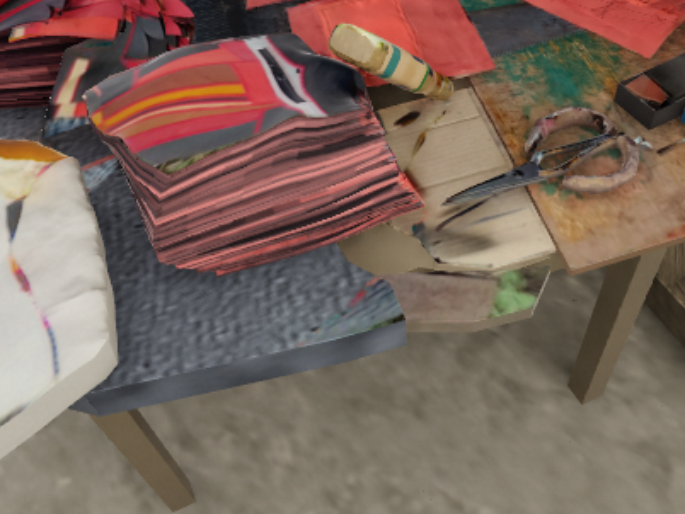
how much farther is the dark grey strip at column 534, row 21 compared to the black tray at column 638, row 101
6 inches
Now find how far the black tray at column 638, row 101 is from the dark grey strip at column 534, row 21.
9 inches
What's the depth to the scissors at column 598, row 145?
32 inches
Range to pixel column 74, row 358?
25 inches
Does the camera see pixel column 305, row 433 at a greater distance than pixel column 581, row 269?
Yes
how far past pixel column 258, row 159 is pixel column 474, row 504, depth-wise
26 inches
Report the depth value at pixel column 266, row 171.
27 inches
